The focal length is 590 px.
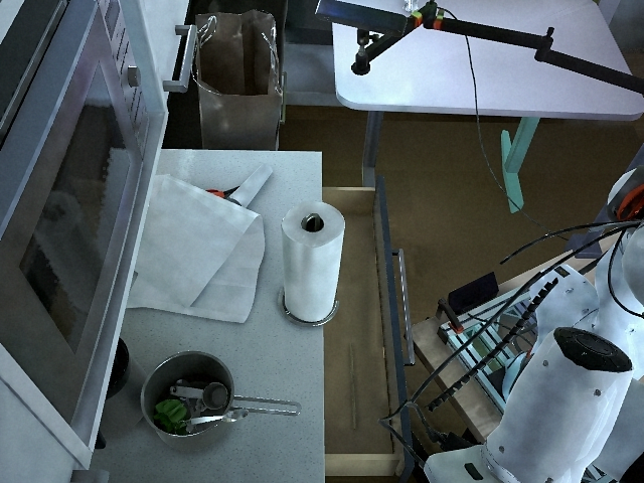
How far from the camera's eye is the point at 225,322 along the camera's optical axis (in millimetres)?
1325

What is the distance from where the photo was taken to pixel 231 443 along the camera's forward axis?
1.163m

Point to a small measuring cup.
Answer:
[219, 392]

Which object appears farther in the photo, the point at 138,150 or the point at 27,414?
the point at 138,150

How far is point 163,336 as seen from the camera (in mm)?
1299

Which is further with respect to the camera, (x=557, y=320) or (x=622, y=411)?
(x=557, y=320)

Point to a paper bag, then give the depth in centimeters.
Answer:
[248,48], 202.5 centimeters

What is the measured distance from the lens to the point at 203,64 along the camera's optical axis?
6.835 ft

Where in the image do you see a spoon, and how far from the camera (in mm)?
(235, 416), 1086 mm

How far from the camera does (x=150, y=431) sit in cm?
117.1

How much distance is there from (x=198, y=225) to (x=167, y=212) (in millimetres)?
99

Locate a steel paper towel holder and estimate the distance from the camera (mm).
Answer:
(295, 322), 1322 mm

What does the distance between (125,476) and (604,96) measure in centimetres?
195.7

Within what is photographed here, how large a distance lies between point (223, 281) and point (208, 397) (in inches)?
11.27

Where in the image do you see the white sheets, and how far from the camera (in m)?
[196,278], 1.361 m

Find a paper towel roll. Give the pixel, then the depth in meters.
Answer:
[317, 254], 1.119 meters

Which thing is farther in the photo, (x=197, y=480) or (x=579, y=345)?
(x=197, y=480)

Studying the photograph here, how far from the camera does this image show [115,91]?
74.5 cm

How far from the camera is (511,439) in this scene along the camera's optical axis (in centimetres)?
52.8

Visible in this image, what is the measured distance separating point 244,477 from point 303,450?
0.123m

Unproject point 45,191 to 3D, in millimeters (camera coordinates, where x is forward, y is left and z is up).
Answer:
(550, 256, 46)

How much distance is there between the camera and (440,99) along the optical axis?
2.085 m

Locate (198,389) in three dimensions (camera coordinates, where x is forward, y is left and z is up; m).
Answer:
(1.181, 0.245, -0.295)
